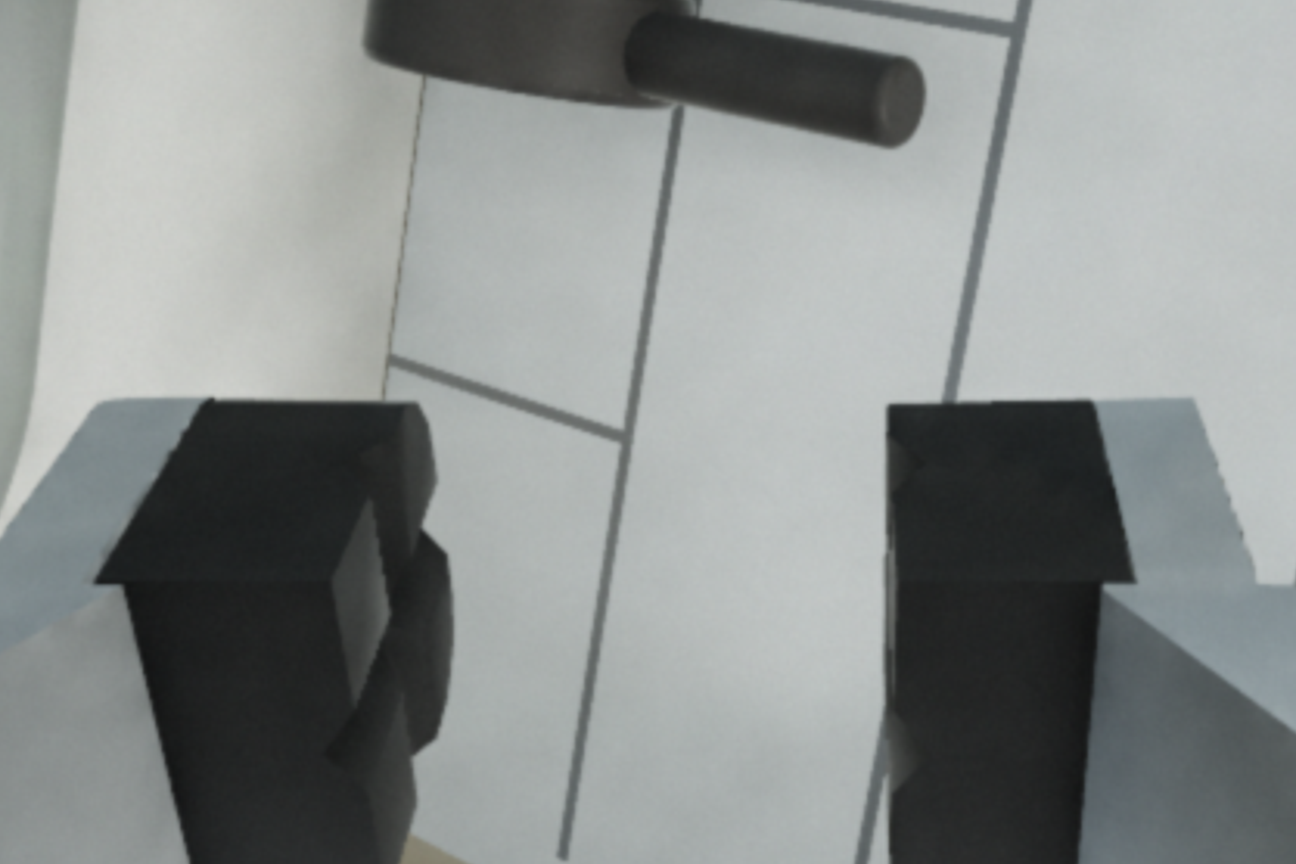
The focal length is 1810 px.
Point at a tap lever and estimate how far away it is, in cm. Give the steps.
Location: (657, 32)
Opposite edges: (364, 1), (925, 100)
Span in the image = sqrt((925 - 364)**2 + (100 - 1)**2) = 570 px
Real span ~ 5.0 cm
Depth = focal length * real span / span in the image = 1810 * 5.0 / 570 = 15.9 cm
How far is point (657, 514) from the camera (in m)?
0.194
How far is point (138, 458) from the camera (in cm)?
7.9
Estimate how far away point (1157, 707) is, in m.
0.069
